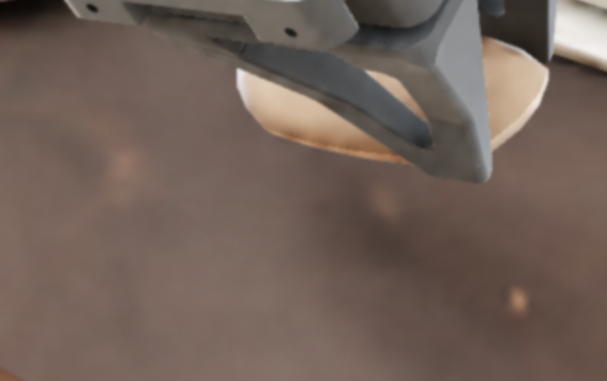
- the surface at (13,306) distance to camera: 0.640m
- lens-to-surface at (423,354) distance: 0.626m
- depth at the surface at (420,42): 0.518m
